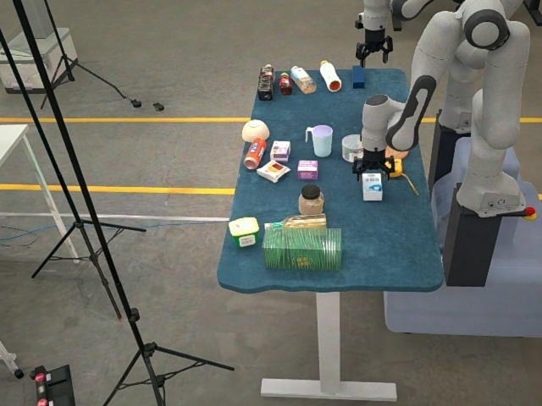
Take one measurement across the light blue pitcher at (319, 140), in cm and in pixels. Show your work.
Physical size ≈ 12.3 cm
Edges: (319, 125), (319, 156)
Size in pixels = 156 - 125 = 31 px
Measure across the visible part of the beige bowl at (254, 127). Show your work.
Physical size ≈ 10.9 cm
Edges: (242, 131), (268, 131)
Size in pixels = 268 - 242 = 26 px
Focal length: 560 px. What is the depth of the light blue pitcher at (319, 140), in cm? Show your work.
Distance from the camera = focal length * physical size / size in pixels = 560 * 12.3 / 31 = 222.2 cm
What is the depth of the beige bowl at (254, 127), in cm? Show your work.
Distance from the camera = focal length * physical size / size in pixels = 560 * 10.9 / 26 = 234.8 cm
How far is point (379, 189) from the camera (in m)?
1.970
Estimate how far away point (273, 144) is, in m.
2.237
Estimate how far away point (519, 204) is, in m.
1.896
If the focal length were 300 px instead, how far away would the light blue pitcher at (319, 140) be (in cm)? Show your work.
Distance from the camera = focal length * physical size / size in pixels = 300 * 12.3 / 31 = 119.0 cm
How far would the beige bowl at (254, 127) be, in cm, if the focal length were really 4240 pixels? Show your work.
Distance from the camera = focal length * physical size / size in pixels = 4240 * 10.9 / 26 = 1777.5 cm
